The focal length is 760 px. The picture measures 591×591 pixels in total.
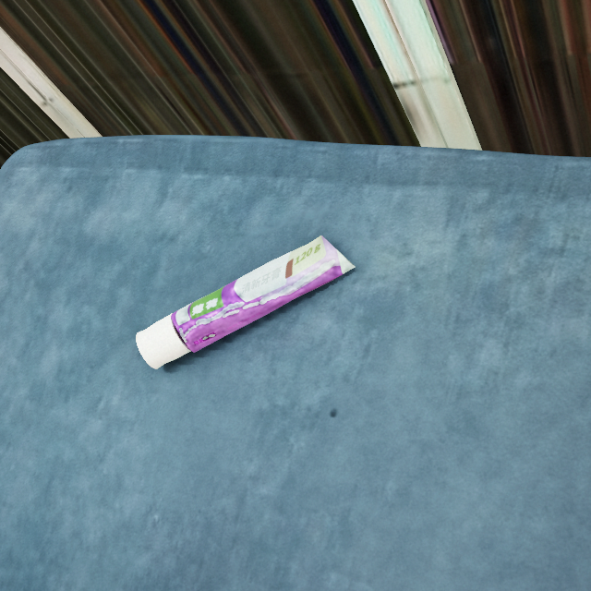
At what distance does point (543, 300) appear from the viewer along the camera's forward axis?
48.2cm

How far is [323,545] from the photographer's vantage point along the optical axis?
0.460m

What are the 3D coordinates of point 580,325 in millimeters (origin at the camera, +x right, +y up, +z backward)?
(173, -18, -463)

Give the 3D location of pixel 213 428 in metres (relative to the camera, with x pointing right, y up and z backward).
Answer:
(-0.058, -0.094, -0.541)

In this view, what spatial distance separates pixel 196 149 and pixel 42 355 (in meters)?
0.235

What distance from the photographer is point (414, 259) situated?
542 millimetres

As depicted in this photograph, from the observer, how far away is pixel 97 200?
0.745m

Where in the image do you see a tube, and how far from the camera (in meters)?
[324, 265], 0.564 meters

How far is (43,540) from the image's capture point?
554 mm

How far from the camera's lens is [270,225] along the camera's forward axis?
623mm

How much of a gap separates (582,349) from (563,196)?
0.385 ft

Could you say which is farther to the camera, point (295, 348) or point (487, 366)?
point (295, 348)

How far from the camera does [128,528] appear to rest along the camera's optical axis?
52.7 centimetres

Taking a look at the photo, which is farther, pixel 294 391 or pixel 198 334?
pixel 198 334

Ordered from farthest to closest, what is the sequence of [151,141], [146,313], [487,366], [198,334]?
1. [151,141]
2. [146,313]
3. [198,334]
4. [487,366]

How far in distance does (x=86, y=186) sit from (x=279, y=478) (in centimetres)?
40.4

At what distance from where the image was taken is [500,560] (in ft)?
1.354

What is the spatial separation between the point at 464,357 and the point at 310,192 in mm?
208
